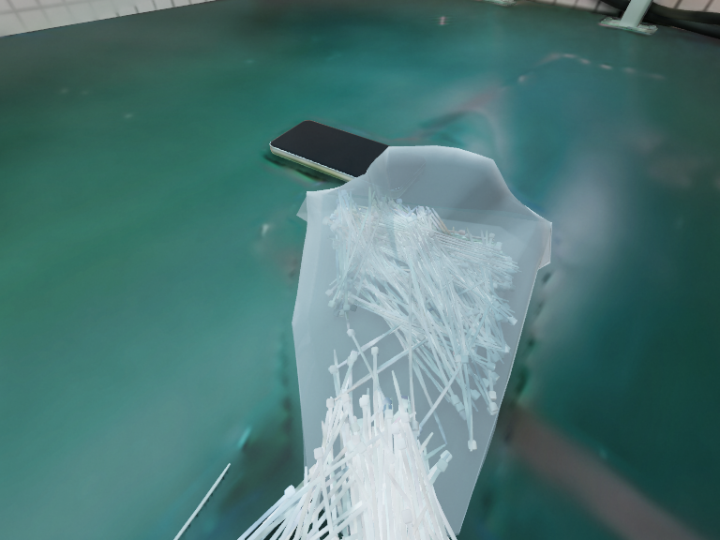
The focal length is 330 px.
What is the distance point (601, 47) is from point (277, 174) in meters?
0.68

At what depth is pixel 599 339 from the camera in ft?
0.71

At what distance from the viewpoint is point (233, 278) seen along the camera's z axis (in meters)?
0.24

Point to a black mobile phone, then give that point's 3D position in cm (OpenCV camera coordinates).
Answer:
[314,137], at (-4.9, -14.2, 35.5)

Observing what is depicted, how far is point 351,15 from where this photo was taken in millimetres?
726

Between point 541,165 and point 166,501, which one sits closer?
point 166,501

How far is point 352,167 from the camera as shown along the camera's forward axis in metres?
0.32

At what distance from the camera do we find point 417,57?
55.9 cm

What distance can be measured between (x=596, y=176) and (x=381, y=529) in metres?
0.37

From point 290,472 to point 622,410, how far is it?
0.18 metres

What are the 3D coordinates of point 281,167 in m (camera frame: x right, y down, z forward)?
(-0.080, -0.104, 0.337)

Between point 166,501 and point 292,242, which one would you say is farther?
point 292,242

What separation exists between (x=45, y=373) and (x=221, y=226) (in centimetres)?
14.5

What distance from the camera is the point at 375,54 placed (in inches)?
22.19

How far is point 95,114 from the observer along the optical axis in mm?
402

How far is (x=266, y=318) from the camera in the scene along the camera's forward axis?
8.69 inches

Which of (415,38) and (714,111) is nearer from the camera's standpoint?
(714,111)

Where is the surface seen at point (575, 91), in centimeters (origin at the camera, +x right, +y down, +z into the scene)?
(31.2, -25.9, 48.0)
